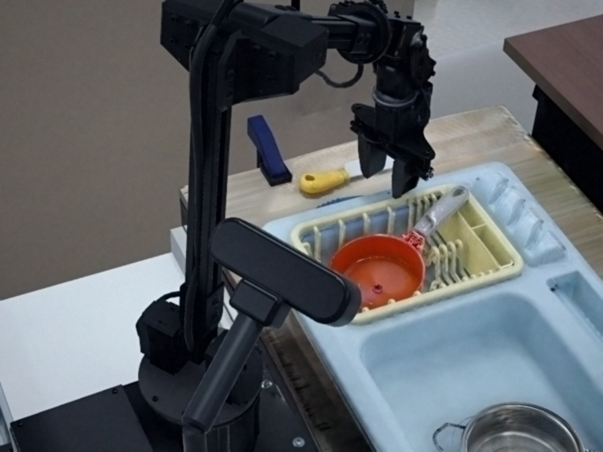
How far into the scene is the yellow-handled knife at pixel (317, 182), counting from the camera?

approx. 1263 mm

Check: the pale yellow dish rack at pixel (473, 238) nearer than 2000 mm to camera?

yes

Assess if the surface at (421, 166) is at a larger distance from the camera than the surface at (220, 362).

yes

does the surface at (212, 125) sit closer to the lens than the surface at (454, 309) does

yes

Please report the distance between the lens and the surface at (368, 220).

approx. 1113 mm

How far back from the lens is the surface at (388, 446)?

approx. 929 mm

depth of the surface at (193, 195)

approx. 822 mm

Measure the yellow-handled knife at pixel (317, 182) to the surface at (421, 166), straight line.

approx. 202 mm

